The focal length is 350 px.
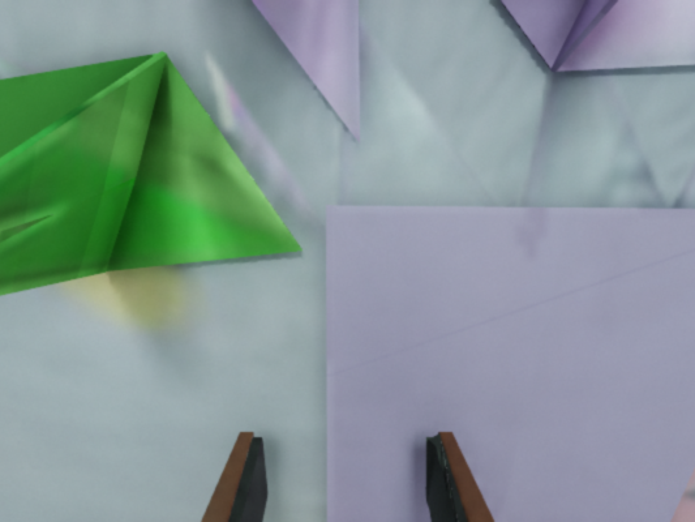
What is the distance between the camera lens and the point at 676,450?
144 mm

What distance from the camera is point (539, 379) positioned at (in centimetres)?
13.1

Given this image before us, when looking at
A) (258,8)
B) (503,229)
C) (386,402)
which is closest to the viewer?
(258,8)

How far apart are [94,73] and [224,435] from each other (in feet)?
0.421

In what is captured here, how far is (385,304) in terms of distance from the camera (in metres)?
0.119

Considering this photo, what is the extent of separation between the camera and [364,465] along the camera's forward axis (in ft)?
0.467

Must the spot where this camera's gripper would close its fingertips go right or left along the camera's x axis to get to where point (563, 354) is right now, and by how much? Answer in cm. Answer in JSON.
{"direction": "right", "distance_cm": 7.7}

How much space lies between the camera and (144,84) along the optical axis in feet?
0.282

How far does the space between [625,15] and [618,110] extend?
0.077 ft

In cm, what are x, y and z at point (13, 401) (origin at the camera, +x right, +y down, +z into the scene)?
(-12.6, 5.3, 13.1)

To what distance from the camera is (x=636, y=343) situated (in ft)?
0.416

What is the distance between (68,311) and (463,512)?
0.445 feet

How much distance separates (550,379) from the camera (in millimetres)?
131

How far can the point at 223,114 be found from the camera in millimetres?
100

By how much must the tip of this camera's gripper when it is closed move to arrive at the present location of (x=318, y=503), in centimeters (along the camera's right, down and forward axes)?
(-1.2, 3.8, 3.8)

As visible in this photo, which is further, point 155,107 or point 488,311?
point 488,311

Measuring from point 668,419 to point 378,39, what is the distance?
172 mm

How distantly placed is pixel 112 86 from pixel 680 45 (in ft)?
0.467

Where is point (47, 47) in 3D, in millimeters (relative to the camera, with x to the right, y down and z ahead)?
(-81, -57, 94)

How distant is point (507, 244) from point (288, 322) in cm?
7.7

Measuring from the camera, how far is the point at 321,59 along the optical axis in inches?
3.74

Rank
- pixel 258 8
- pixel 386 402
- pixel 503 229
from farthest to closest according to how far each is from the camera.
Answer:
pixel 386 402 → pixel 503 229 → pixel 258 8

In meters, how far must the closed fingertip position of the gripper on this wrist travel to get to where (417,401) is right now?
0.035

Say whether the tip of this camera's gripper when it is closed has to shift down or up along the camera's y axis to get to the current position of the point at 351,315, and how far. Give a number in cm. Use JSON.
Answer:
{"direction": "up", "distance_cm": 4.8}

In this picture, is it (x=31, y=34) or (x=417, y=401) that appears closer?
(x=31, y=34)

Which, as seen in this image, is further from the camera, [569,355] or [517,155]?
[569,355]

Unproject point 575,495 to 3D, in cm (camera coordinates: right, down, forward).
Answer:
(9.6, 9.8, 15.1)
